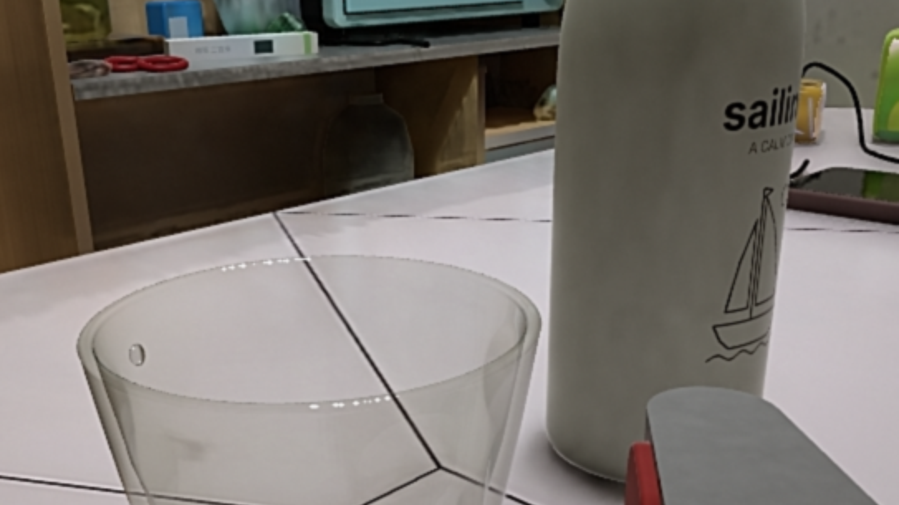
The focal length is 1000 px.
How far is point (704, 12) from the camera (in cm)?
24.7
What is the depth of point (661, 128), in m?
0.258
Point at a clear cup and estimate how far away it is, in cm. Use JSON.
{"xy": [326, 437], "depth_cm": 15.0}
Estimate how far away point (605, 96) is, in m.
0.264
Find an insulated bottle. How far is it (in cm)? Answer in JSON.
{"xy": [654, 45], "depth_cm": 25.2}
